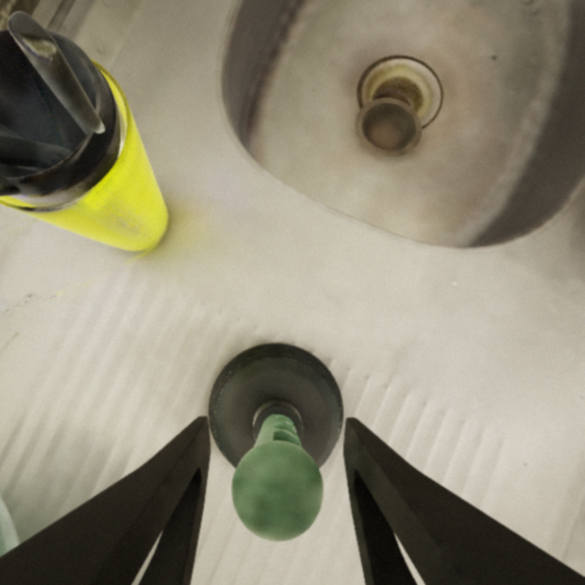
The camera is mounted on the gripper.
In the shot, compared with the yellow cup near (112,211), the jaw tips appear lower.
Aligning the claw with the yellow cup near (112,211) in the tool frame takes 0.08 m to the left and 0.05 m up.
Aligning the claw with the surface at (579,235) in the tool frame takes 0.22 m to the right and 0.02 m up.
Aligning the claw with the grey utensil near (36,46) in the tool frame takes 0.06 m to the left and 0.10 m up.
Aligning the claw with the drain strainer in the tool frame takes 0.13 m to the right and 0.11 m up.
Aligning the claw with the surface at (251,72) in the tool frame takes 0.03 m to the left and 0.16 m up.
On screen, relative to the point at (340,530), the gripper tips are higher.
